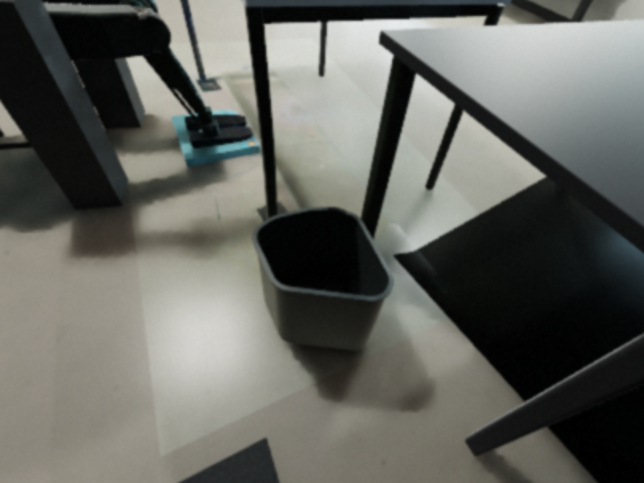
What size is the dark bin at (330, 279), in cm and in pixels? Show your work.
Actual size: about 40.1 cm
Edge pixels: (312, 207), (341, 349)
Size in pixels = sqrt((341 - 312)^2 + (349 - 207)^2) = 145 px
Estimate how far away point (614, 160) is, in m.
0.428
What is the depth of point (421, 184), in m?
1.517
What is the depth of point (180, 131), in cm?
146.8
